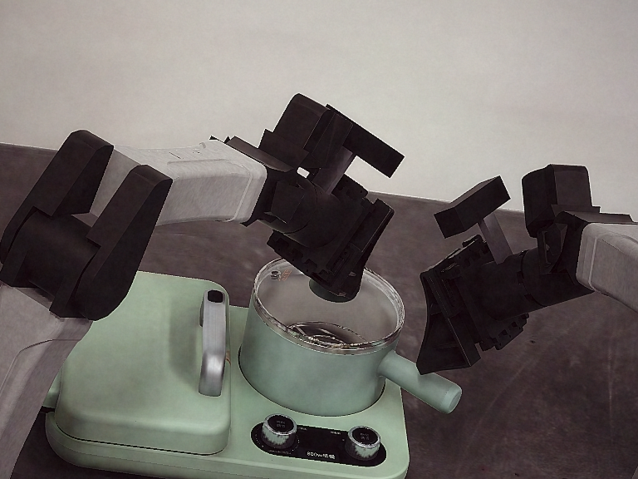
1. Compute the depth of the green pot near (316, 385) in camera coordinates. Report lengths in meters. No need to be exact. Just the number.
1.9
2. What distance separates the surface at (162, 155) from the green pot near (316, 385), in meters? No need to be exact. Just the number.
0.4
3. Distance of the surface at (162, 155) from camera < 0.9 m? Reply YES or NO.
NO
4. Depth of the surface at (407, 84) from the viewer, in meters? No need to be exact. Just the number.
2.3
